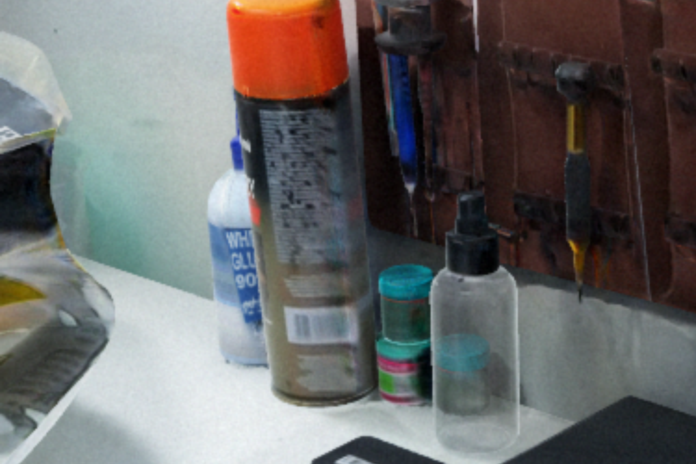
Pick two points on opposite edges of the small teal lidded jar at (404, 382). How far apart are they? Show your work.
Physical span ~ 2.2 cm
Endpoints: (404, 364), (404, 406)
Span in the image = 406 - 364 = 42 px
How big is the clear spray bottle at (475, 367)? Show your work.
Physical span ~ 8.5 cm
Endpoints: (473, 276), (477, 454)
Span in the image = sqrt((477 - 473)**2 + (454 - 276)**2) = 178 px
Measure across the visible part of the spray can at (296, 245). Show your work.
Physical span ~ 5.4 cm
Endpoints: (254, 251), (365, 237)
Span in the image = sqrt((365 - 254)**2 + (251 - 237)**2) = 112 px
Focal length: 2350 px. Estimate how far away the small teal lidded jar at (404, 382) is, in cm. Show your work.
Distance from the camera = focal length * physical span / span in the image = 2350 * 2.2 / 42 = 123.1 cm
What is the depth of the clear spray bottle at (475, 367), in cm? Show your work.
Distance from the camera = focal length * physical span / span in the image = 2350 * 8.5 / 178 = 112.2 cm
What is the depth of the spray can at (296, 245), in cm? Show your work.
Distance from the camera = focal length * physical span / span in the image = 2350 * 5.4 / 112 = 113.3 cm
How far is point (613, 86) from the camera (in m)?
1.038
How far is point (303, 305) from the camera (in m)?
1.138
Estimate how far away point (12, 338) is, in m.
1.061
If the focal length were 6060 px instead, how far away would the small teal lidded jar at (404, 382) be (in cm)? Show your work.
Distance from the camera = focal length * physical span / span in the image = 6060 * 2.2 / 42 = 317.4 cm
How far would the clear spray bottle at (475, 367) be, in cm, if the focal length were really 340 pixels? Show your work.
Distance from the camera = focal length * physical span / span in the image = 340 * 8.5 / 178 = 16.2 cm
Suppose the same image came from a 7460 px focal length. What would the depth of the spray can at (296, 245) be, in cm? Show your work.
Distance from the camera = focal length * physical span / span in the image = 7460 * 5.4 / 112 = 359.7 cm
